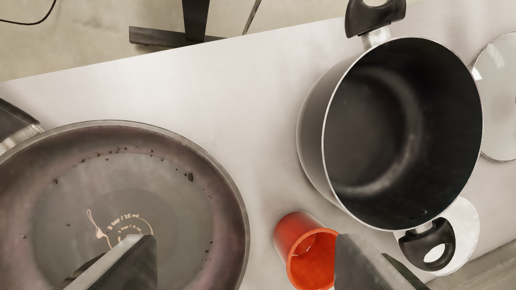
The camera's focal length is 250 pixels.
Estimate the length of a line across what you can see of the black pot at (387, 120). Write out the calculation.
Actual size ≈ 26.0 cm
Edge pixels: (301, 106), (480, 152)
Size in the image = √((480 − 301)² + (152 − 106)²) = 185 px
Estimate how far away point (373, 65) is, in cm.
39.1
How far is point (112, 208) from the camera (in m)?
0.33
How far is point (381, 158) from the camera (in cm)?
42.6
